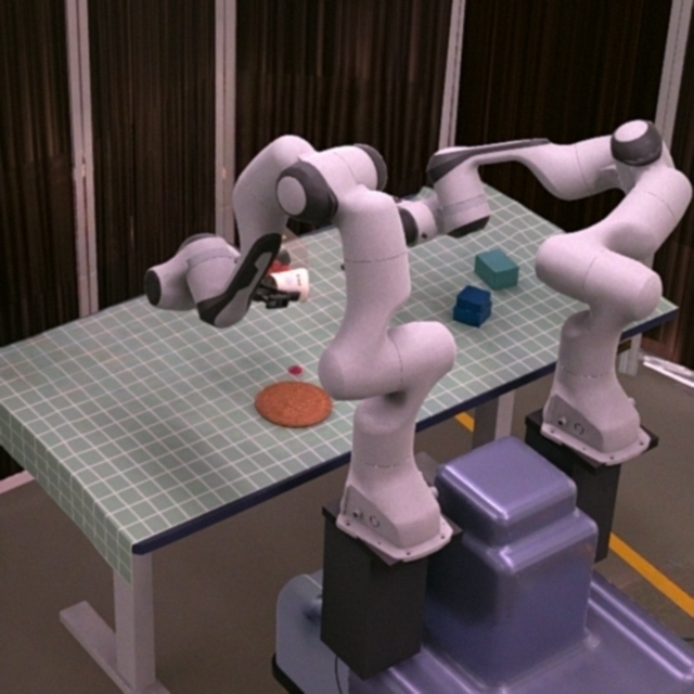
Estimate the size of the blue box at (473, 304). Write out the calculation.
Actual span ≈ 8.3 cm
Edges: (467, 325), (479, 288)
Span in the image = sqrt((479 - 467)^2 + (325 - 288)^2) = 39 px
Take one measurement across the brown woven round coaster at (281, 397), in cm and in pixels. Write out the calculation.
Actual span ≈ 15.5 cm
Edges: (255, 404), (332, 404)
Span in the image = 332 - 255 = 77 px
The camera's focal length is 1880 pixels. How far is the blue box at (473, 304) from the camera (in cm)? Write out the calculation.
Depth = focal length * actual span / span in the image = 1880 * 8.3 / 39 = 400.1 cm
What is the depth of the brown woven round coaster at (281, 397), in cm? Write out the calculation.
Depth = focal length * actual span / span in the image = 1880 * 15.5 / 77 = 378.4 cm
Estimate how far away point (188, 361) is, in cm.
387.5
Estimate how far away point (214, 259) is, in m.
3.50
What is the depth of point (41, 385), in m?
3.79
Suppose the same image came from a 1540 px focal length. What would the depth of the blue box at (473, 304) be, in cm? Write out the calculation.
Depth = focal length * actual span / span in the image = 1540 * 8.3 / 39 = 327.7 cm
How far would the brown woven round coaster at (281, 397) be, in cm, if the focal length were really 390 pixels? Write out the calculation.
Depth = focal length * actual span / span in the image = 390 * 15.5 / 77 = 78.5 cm
